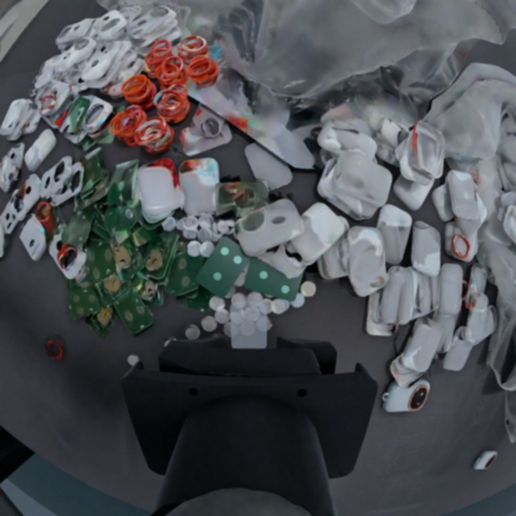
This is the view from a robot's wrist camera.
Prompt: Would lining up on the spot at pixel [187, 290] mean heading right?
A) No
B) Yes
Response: A) No

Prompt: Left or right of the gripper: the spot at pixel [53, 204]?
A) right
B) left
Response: B) left

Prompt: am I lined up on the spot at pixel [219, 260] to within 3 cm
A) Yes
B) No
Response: B) No

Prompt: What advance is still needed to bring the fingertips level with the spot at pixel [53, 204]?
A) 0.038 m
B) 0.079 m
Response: A) 0.038 m

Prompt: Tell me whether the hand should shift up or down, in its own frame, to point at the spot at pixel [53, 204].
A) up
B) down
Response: A) up

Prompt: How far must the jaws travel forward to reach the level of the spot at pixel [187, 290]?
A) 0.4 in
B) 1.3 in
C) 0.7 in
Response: B) 1.3 in

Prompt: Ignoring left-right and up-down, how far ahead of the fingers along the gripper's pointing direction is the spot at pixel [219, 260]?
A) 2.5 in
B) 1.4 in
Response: B) 1.4 in

